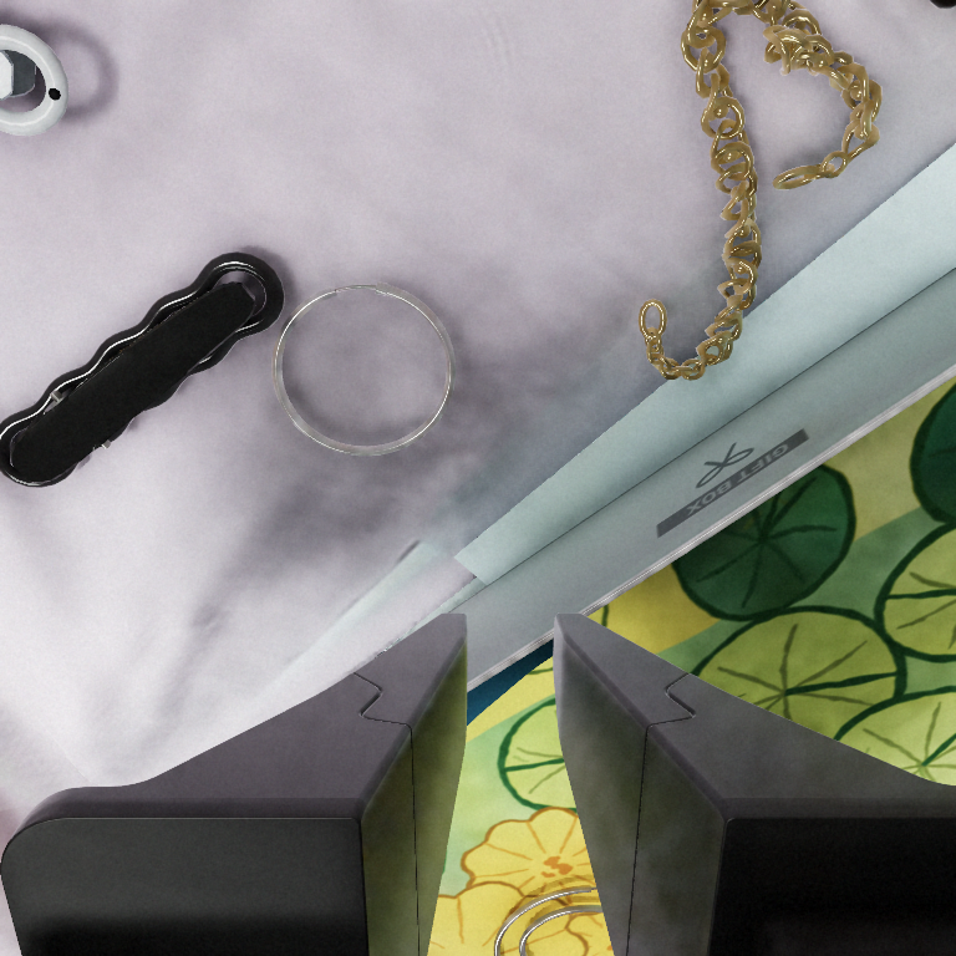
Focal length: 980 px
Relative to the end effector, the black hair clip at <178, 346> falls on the left.
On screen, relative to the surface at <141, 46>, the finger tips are lower.
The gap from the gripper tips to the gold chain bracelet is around 9.8 cm.
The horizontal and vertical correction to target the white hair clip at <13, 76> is 7.3 cm left and 7.8 cm up.
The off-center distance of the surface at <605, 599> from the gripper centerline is 1.6 cm right.
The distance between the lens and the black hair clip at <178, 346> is 16.8 cm.
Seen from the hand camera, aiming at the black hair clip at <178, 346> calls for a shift up.
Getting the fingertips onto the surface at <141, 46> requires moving 5.7 cm left, 8.2 cm up and 3.6 cm forward.
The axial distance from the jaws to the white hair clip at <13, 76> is 2.6 cm.
